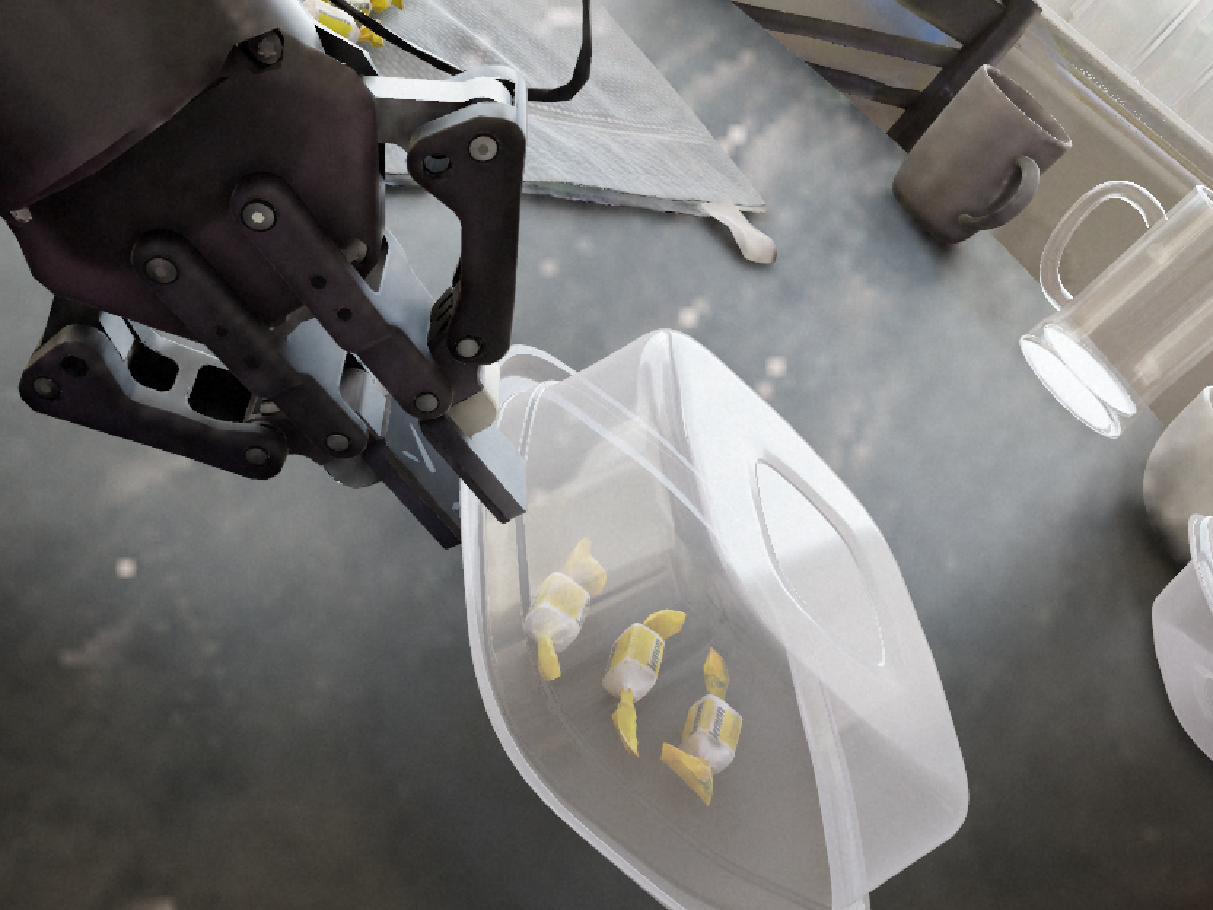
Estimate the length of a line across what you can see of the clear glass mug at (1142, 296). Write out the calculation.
Real span ≈ 13.4 cm
Edge pixels: (1068, 211), (1198, 361)
Span in pixels = √((1198 − 1068)² + (361 − 211)²) = 198 px
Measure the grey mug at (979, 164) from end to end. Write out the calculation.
Real span ≈ 13.3 cm
Edge pixels: (925, 230), (1035, 98)
Span in pixels = √((1035 − 925)² + (230 − 98)²) = 172 px
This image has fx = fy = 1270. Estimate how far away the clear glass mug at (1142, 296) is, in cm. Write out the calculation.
Distance = focal length × real span ÷ span in pixels = 1270 × 13.4 ÷ 198 = 85.9 cm
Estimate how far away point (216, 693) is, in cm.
28.9
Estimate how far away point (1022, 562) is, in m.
0.64
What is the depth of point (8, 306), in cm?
32.9
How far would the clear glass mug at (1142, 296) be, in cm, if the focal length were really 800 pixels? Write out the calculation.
Distance = focal length × real span ÷ span in pixels = 800 × 13.4 ÷ 198 = 54.1 cm
